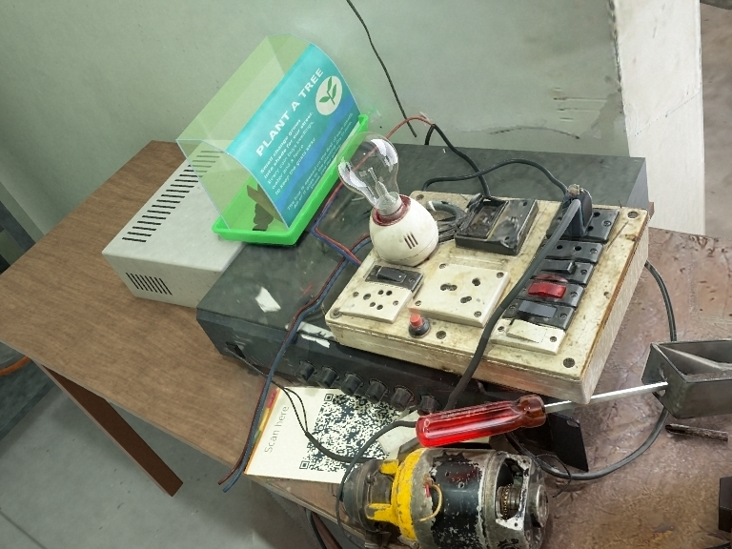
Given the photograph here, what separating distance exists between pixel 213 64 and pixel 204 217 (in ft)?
1.043

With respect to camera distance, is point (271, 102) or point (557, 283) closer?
point (557, 283)

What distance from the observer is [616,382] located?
0.739m

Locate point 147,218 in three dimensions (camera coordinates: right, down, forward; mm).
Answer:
(-324, -83, 1069)

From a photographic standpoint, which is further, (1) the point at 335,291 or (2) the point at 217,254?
(2) the point at 217,254

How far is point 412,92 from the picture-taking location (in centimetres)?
100.6

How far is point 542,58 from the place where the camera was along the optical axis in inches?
33.73

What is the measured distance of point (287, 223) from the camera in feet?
2.959

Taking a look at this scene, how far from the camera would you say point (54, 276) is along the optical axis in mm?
1226

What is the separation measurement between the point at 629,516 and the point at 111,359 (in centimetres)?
71.0

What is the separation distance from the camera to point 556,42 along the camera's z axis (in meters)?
0.832

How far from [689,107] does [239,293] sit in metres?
0.710

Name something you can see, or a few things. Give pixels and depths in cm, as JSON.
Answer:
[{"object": "red screwdriver", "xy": [488, 420], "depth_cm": 59.8}, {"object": "grey metal bracket", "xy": [700, 396], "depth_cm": 62.9}, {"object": "cream power board", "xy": [438, 283], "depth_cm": 69.2}, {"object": "clear green box", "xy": [280, 146], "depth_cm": 89.6}]

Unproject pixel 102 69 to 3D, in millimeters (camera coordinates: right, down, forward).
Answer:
(-504, -393, 1381)

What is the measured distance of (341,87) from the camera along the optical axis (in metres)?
1.003

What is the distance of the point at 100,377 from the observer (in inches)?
39.43

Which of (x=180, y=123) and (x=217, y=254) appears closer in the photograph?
(x=217, y=254)

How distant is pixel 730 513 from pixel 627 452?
0.115 meters
